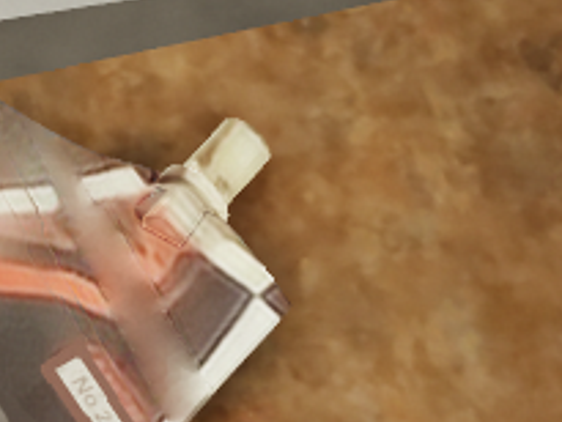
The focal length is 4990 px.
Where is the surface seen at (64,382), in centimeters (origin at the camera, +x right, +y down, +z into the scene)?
(-5.3, 4.2, 123.3)

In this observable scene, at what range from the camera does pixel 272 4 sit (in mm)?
2340

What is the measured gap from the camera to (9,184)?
4.130 ft

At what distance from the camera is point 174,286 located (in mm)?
1242

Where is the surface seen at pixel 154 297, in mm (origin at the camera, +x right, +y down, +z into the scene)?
(-31, 21, 1242)

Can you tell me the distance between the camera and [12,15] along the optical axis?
232.3 cm

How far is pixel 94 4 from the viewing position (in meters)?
2.33

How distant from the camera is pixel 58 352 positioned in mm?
1237

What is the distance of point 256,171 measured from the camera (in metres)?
1.26

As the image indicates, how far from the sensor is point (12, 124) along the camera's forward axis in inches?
49.88

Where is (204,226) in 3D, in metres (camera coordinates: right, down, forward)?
(-0.019, 0.004, 1.249)

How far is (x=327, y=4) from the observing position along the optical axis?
234.3cm
